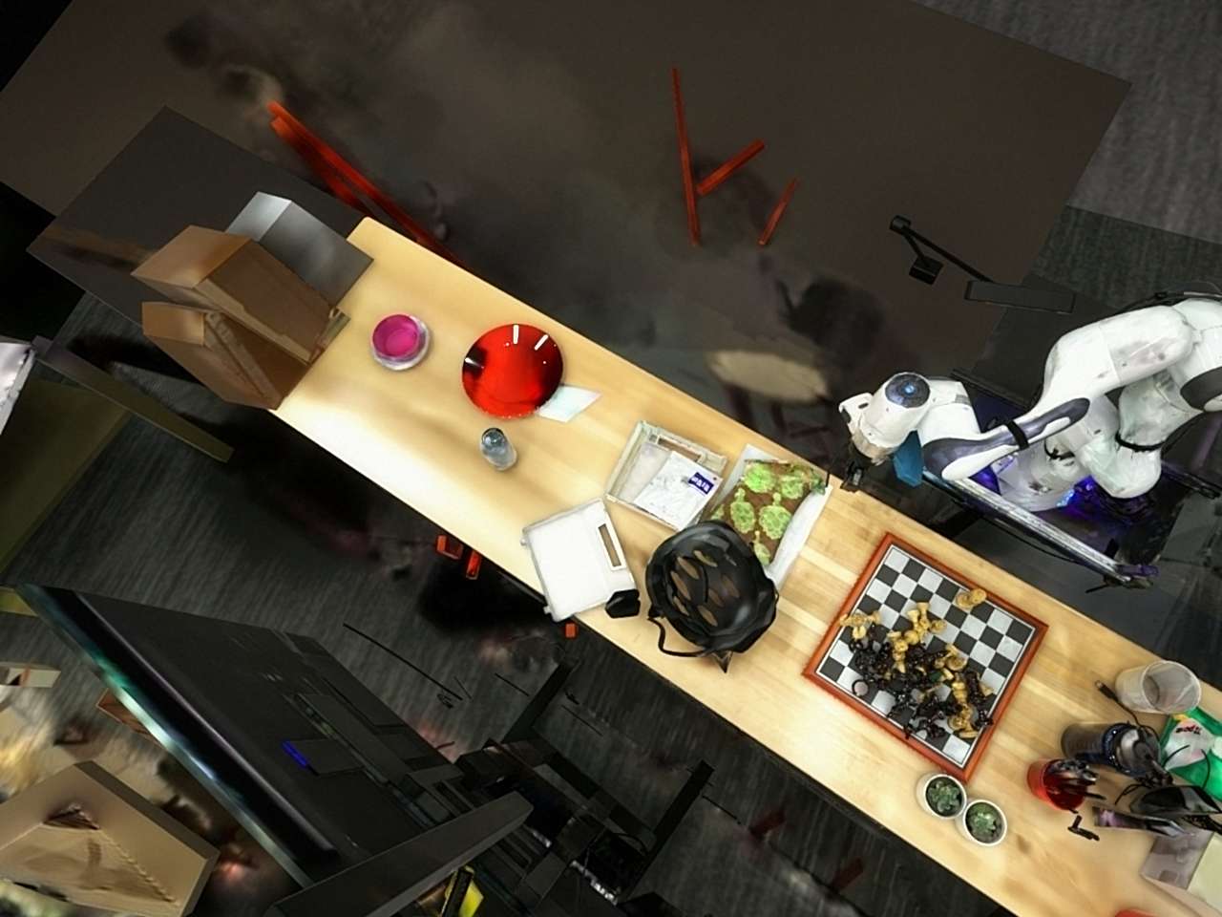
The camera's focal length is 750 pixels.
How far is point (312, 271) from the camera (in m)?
1.890
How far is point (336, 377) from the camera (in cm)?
196.0
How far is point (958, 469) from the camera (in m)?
1.272
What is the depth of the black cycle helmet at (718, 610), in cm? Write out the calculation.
Actual size: about 27.7 cm
Edge pixels: (655, 550), (753, 643)
Apparent size = sqrt((753 - 655)^2 + (643 - 550)^2) = 135 px
Distance from the camera = focal length * actual size / apparent size = 750 * 27.7 / 135 = 153.9 cm
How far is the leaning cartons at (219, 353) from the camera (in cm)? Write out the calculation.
Actual size: about 39.5 cm
Edge pixels: (142, 307), (288, 395)
Apparent size = sqrt((288 - 142)^2 + (395 - 307)^2) = 170 px
Distance from the camera = focal length * actual size / apparent size = 750 * 39.5 / 170 = 174.3 cm
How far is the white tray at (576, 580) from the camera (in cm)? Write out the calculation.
Actual size: about 23.1 cm
Edge pixels: (557, 514), (593, 607)
Apparent size = sqrt((593 - 557)^2 + (607 - 514)^2) = 100 px
Distance from the camera = focal length * actual size / apparent size = 750 * 23.1 / 100 = 173.2 cm
